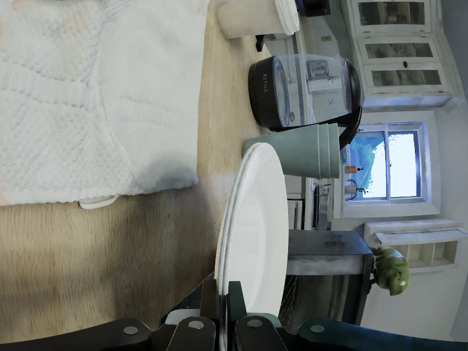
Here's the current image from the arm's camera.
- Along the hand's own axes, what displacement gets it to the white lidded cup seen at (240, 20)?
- 36 mm right; 295 mm up; 182 mm forward
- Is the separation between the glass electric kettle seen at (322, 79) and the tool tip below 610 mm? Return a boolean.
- true
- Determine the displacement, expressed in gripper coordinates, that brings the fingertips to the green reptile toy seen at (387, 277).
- 193 mm right; 60 mm down; 96 mm forward
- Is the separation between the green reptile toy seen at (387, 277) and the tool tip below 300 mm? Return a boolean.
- true
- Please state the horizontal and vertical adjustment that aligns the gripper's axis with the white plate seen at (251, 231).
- 24 mm right; 19 mm up
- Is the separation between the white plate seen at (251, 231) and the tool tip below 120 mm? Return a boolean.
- true
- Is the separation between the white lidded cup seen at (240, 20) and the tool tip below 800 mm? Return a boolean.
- true
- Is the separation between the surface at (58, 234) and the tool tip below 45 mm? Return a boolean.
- false
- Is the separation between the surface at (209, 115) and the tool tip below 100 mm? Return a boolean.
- false
